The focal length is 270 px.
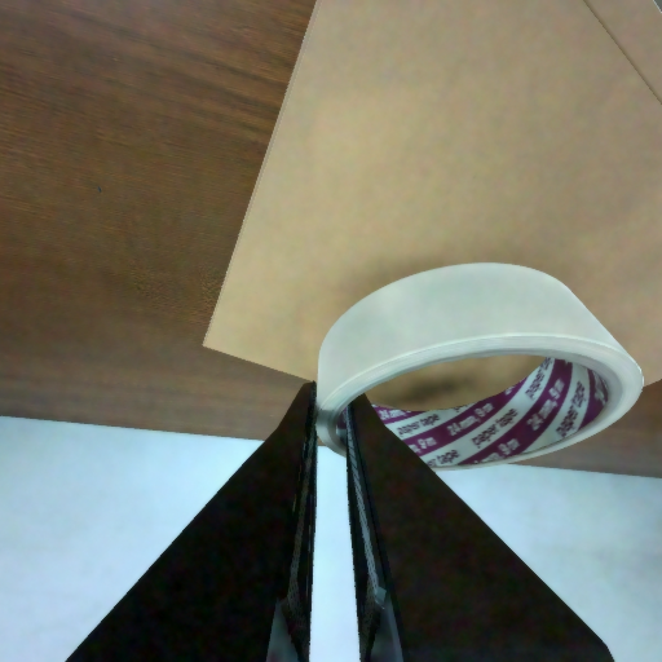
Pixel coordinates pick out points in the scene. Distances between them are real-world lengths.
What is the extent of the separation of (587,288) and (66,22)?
240 millimetres

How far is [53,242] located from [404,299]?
10.00 inches

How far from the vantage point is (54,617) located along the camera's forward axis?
10.20 inches

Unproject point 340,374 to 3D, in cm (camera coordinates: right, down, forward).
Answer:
(0.3, 1.1, 7.1)

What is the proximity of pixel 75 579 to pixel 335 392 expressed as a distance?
41.1 cm

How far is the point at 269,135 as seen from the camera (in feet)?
0.487

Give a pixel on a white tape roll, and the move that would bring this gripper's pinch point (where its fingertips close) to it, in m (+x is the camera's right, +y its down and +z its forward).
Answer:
(472, 320), offset (0.030, -0.024, -0.045)

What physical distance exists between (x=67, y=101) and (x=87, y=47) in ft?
0.096

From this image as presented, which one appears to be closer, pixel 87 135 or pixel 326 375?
pixel 326 375

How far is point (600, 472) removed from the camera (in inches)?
19.64

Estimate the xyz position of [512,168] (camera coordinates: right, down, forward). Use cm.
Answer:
(4.6, -4.1, 6.8)

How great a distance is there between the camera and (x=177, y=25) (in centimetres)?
12.1

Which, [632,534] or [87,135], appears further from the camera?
[632,534]

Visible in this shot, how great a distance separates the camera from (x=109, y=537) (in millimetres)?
306

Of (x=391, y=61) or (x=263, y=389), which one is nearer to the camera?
(x=391, y=61)

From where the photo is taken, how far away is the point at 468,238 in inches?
3.19

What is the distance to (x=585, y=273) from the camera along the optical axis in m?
0.089

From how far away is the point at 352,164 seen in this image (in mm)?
68
